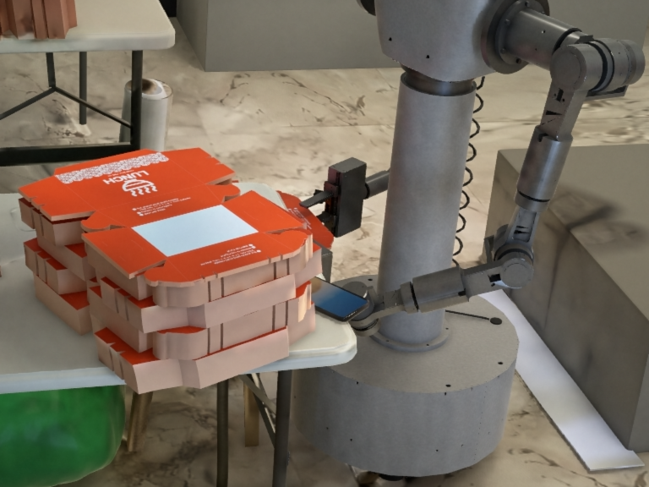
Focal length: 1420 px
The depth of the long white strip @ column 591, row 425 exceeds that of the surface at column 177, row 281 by 137 centimeters.
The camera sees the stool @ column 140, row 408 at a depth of 315 centimeters.
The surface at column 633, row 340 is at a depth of 327 centimeters.
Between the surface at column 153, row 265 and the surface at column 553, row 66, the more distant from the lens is the surface at column 553, row 66.
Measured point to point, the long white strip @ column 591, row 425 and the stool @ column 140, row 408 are 109 centimeters apart.
